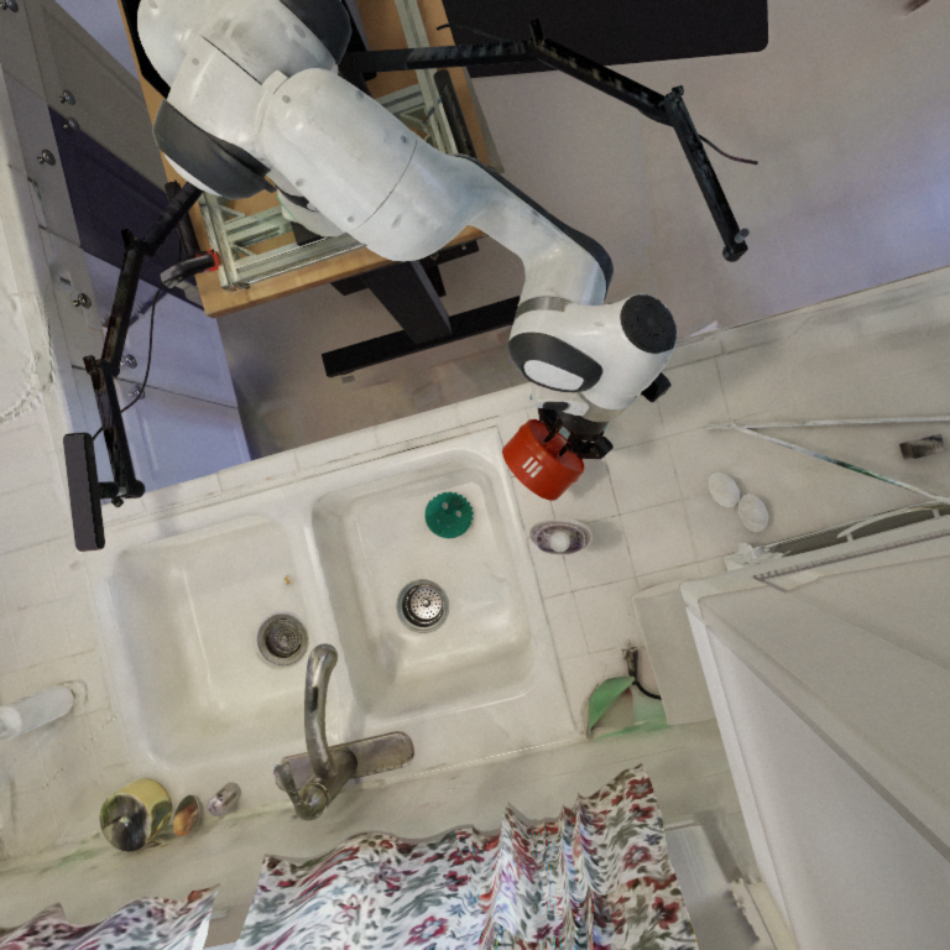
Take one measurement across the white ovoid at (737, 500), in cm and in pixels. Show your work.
Physical size ≈ 12.5 cm
Edges: (710, 476), (766, 525)
Size in pixels = √((766 - 710)² + (525 - 476)²) = 74 px
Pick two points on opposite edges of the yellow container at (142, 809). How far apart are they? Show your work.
Physical size ≈ 10.5 cm
Edges: (117, 791), (154, 836)
Size in pixels = √((154 - 117)² + (836 - 791)²) = 58 px
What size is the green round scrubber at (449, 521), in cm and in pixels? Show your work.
Physical size ≈ 9.7 cm
Edges: (449, 491), (449, 539)
Size in pixels = 539 - 491 = 48 px
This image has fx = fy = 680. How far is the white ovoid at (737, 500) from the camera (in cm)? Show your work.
Depth = focal length × physical size / size in pixels = 680 × 12.5 / 74 = 114.9 cm
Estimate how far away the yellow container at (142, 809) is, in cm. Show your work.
Depth = focal length × physical size / size in pixels = 680 × 10.5 / 58 = 123.1 cm
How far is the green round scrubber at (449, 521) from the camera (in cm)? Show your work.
Depth = focal length × physical size / size in pixels = 680 × 9.7 / 48 = 137.4 cm
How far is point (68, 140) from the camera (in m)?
1.606
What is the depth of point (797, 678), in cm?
35.9
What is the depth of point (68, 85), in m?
1.666
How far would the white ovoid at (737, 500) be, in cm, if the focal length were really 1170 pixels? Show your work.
Depth = focal length × physical size / size in pixels = 1170 × 12.5 / 74 = 197.6 cm
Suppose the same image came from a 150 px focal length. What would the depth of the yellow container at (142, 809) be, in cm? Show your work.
Depth = focal length × physical size / size in pixels = 150 × 10.5 / 58 = 27.2 cm
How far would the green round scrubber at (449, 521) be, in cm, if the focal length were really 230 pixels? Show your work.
Depth = focal length × physical size / size in pixels = 230 × 9.7 / 48 = 46.5 cm
